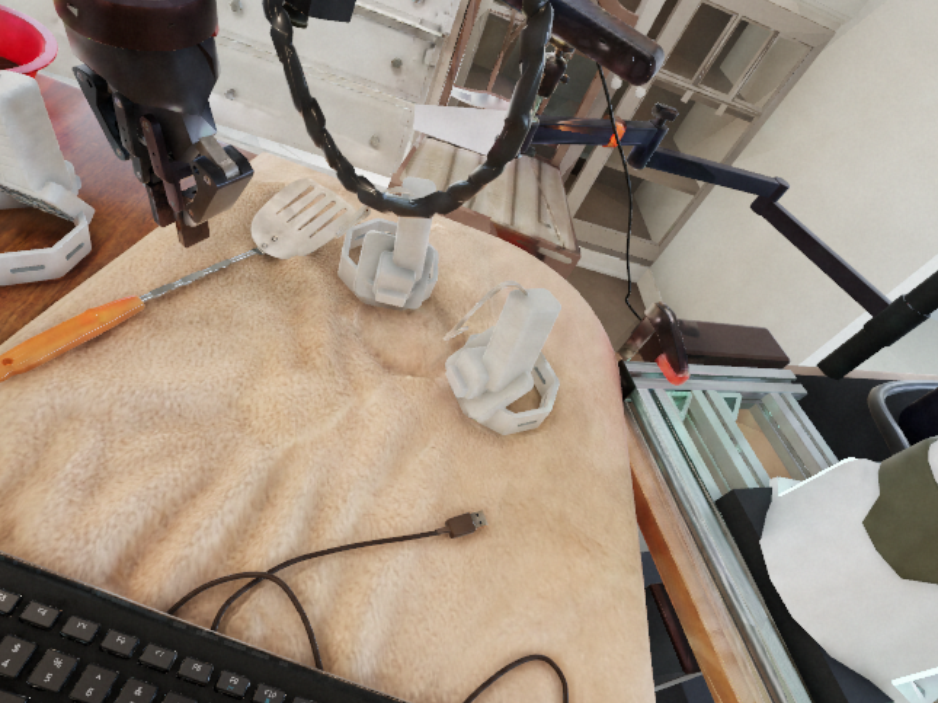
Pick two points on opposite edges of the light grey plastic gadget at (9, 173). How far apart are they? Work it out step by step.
Physical size: about 14.4 cm
Edges: (8, 71), (11, 285)
Size in the image = sqrt((11 - 8)^2 + (285 - 71)^2) = 214 px
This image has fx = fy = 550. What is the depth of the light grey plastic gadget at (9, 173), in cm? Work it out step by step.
Distance = focal length * physical size / size in the image = 550 * 14.4 / 214 = 37.0 cm
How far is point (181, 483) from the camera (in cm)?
35.0
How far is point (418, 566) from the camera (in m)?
0.373
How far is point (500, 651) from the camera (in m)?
0.355
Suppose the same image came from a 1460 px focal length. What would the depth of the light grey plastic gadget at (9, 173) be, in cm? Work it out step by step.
Distance = focal length * physical size / size in the image = 1460 * 14.4 / 214 = 98.2 cm
